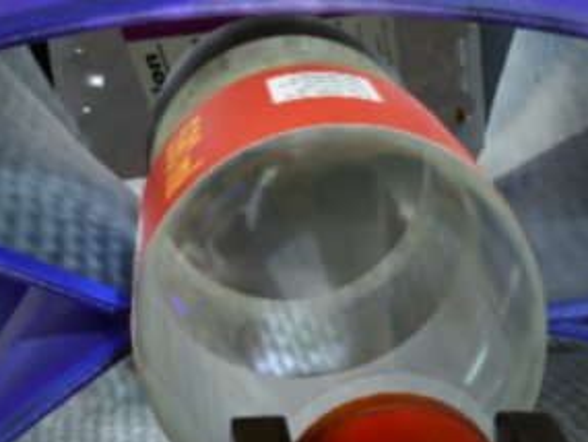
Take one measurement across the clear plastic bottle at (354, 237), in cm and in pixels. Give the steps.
Actual size ≈ 6.3 cm
Opposite edges: (134, 277), (513, 209)
Size in pixels = √((513 − 134)² + (277 − 209)²) = 385 px
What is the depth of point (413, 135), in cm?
20.5
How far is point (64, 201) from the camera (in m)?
0.34
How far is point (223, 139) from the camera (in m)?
0.22
